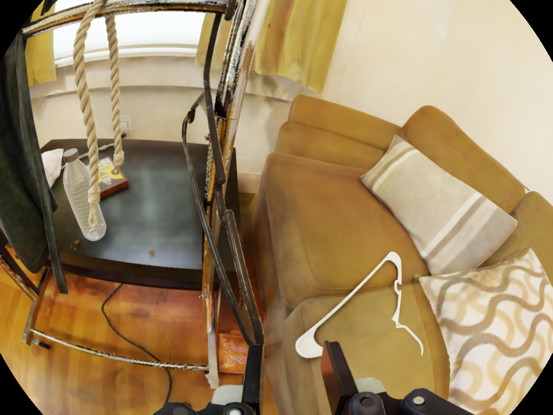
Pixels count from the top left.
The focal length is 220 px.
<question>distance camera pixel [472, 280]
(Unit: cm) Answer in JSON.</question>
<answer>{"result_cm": 32.0}</answer>
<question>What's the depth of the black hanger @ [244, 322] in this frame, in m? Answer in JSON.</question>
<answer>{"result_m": 0.145}</answer>
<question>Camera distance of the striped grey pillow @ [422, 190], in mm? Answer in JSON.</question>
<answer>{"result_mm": 646}</answer>
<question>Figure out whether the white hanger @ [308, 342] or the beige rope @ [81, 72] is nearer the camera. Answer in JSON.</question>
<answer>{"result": "beige rope"}</answer>
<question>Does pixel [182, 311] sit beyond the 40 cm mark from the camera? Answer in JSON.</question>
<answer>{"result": true}</answer>
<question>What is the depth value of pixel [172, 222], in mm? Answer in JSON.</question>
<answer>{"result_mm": 455}</answer>
